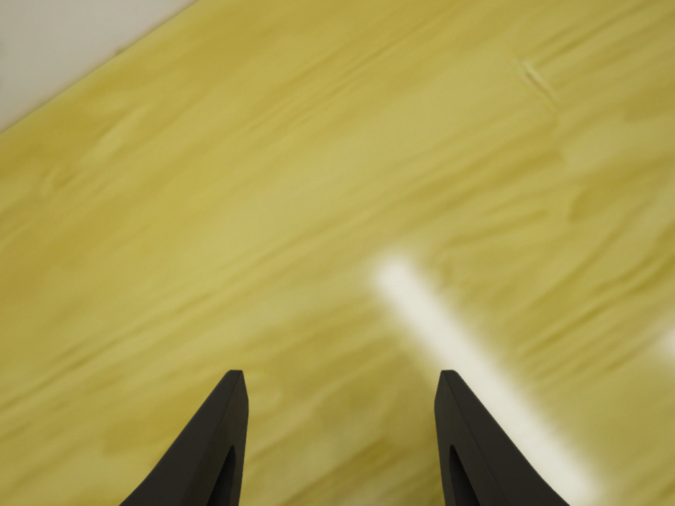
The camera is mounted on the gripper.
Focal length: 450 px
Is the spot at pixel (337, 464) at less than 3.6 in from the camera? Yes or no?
No

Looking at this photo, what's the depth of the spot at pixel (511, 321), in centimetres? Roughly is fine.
Approximately 20 cm

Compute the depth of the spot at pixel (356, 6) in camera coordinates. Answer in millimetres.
Approximately 248 mm

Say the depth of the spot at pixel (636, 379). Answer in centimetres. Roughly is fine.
Approximately 18 cm

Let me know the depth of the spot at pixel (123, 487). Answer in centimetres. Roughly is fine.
Approximately 21 cm

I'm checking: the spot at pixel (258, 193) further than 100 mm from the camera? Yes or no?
Yes

